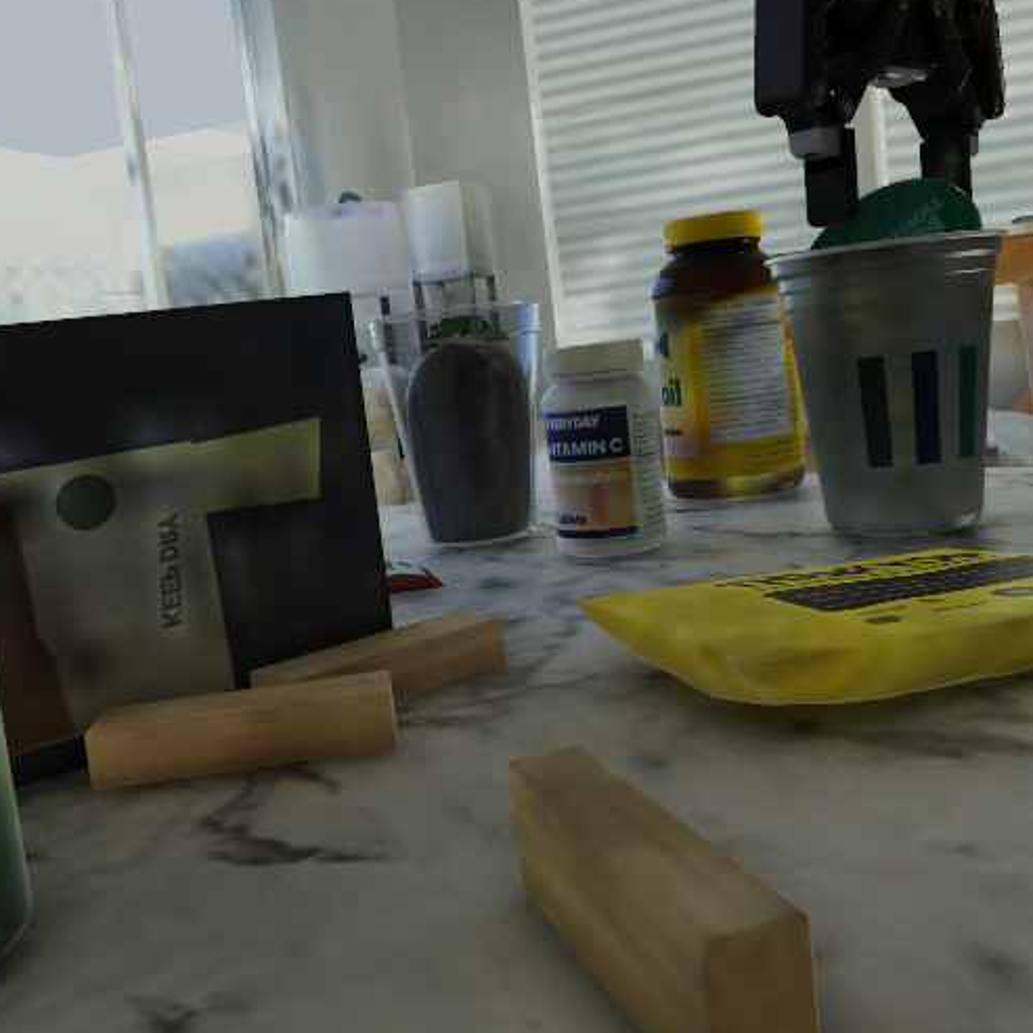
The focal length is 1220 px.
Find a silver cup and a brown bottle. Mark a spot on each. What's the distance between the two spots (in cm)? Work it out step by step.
Silver cup: at (862, 384), depth ≈ 49.6 cm
Brown bottle: at (757, 428), depth ≈ 65.9 cm
Gap across the image ≈ 1.1 cm
Depth gap = 65.9 − 49.6 = 16.3 cm
Distance = √(gap across the image² + depth gap²) = √(1.1² + 16.3²) = 16.3 cm
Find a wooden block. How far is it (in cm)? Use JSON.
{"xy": [612, 870], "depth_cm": 16.9}
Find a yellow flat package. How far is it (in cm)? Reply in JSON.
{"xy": [960, 591], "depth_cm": 33.2}
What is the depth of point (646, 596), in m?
0.355
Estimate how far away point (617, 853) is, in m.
0.170
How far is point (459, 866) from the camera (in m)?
0.232
